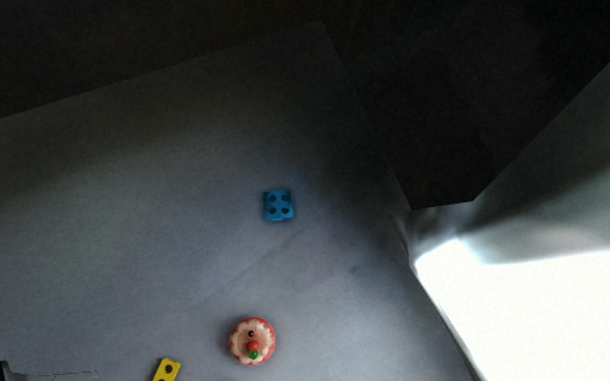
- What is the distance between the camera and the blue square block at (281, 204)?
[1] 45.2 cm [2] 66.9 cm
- [2]
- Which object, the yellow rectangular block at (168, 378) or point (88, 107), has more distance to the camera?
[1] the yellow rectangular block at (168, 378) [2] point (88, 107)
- [2]
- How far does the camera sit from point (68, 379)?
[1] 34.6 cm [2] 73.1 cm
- [1]
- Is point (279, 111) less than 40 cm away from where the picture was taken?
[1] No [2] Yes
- [1]
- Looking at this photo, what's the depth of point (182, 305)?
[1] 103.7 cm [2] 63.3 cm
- [2]
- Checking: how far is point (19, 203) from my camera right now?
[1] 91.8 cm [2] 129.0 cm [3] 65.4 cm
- [3]
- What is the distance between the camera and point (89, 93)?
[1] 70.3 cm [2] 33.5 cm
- [1]
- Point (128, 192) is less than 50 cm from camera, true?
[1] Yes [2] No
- [2]
